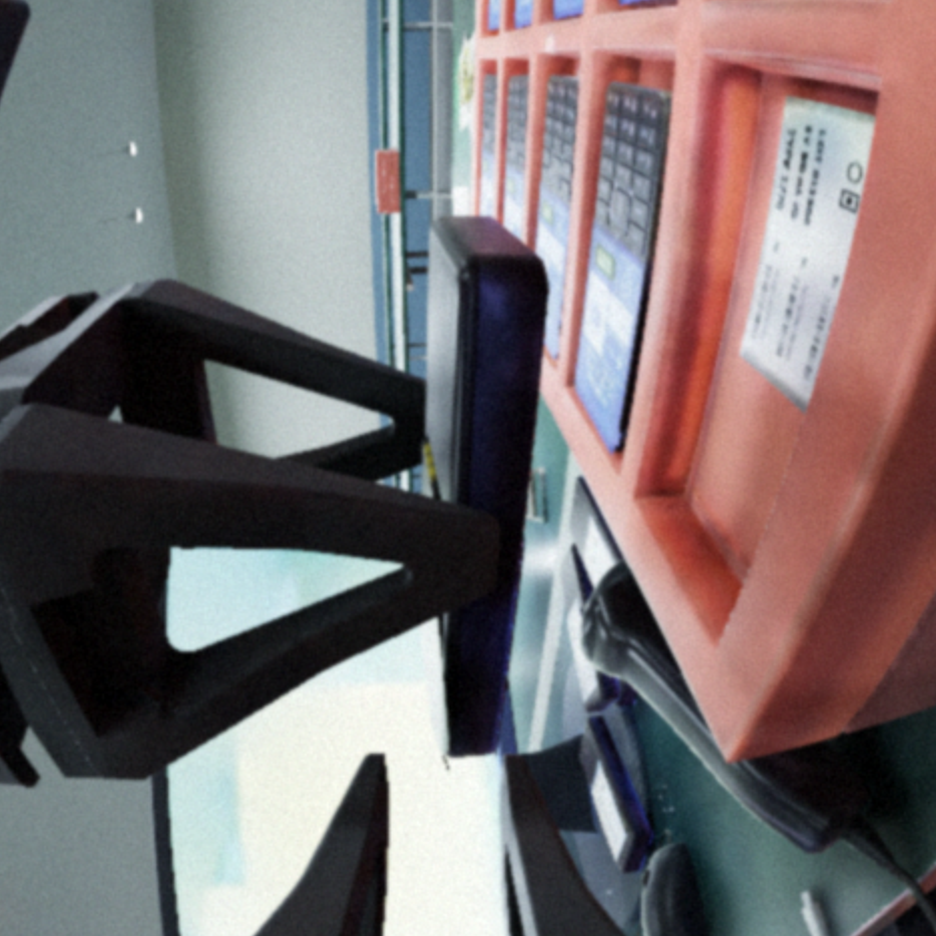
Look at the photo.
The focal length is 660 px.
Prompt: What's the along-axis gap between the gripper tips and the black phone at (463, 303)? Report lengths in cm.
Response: 2.2 cm along the approach axis.

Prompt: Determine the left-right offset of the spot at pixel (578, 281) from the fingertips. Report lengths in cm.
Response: Close to 4.5 cm right.

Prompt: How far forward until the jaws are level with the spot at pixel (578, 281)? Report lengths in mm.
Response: Still 160 mm.

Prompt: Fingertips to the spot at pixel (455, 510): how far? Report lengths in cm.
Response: Approximately 4.7 cm.

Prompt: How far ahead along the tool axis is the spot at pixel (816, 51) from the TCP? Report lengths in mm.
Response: About 43 mm, forward only.

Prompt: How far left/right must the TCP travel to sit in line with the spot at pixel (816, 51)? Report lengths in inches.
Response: Probably 2.5 in right.

